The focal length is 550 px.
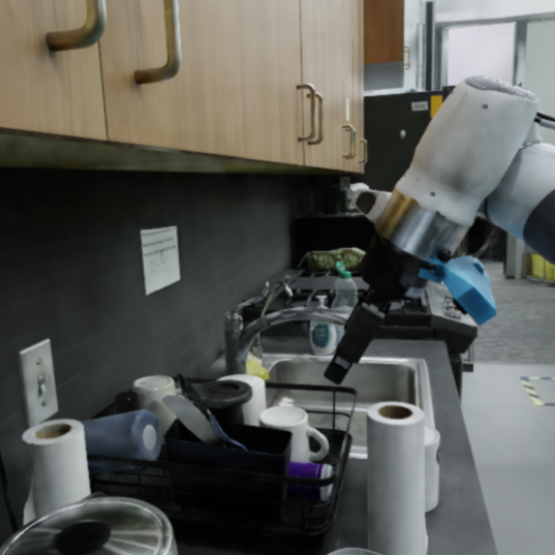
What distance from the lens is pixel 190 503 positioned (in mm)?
716

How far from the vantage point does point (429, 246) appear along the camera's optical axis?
1.789 feet

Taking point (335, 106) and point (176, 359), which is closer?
point (176, 359)

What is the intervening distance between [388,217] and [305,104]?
2.142ft

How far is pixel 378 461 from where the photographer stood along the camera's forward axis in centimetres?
62.5

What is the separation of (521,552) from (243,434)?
1.73m

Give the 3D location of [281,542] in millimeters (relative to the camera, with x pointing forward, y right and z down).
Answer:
(683, 5, 335)

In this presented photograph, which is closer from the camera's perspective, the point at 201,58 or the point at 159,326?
the point at 201,58

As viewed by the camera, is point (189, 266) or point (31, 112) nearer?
point (31, 112)

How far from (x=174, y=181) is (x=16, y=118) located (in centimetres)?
95.5

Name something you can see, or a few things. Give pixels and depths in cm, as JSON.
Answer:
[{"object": "paper towel roll", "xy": [400, 482], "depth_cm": 61.8}]

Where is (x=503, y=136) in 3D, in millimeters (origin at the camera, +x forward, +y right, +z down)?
(506, 205, -127)

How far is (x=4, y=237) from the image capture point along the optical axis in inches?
27.06

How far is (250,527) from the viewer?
68.2 centimetres

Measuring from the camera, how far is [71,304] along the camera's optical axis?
830 mm

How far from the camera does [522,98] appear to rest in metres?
0.50

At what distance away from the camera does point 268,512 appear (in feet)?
2.26

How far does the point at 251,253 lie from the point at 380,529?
1.29 metres
